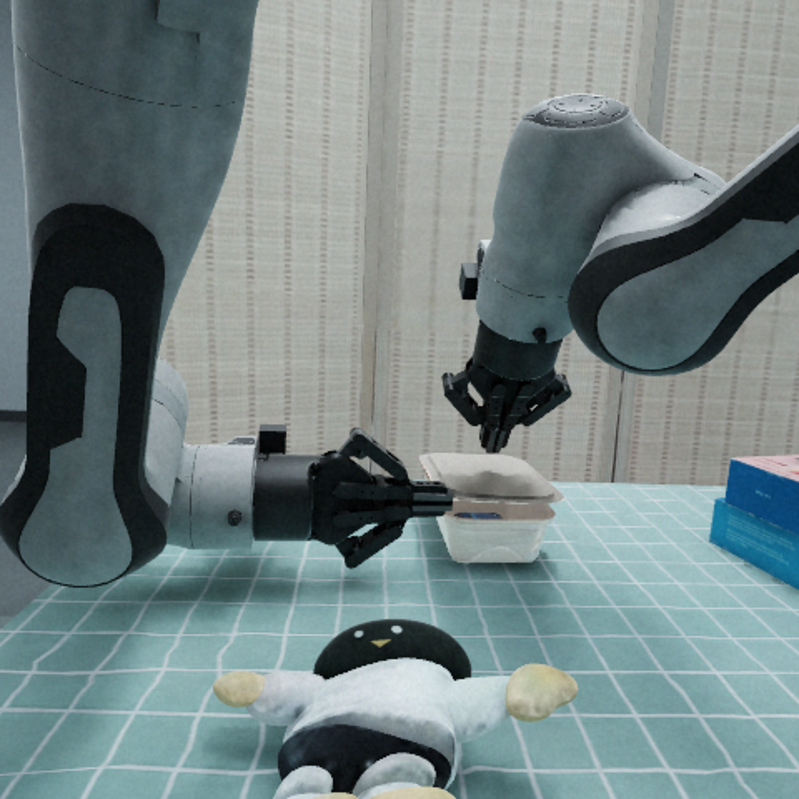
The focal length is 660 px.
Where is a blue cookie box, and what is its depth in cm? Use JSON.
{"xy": [776, 558], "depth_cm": 63.5}
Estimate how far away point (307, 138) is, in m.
1.144
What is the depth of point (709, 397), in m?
1.325
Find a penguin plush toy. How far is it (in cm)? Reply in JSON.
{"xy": [372, 684], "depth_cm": 35.6}
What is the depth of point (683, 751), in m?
0.390
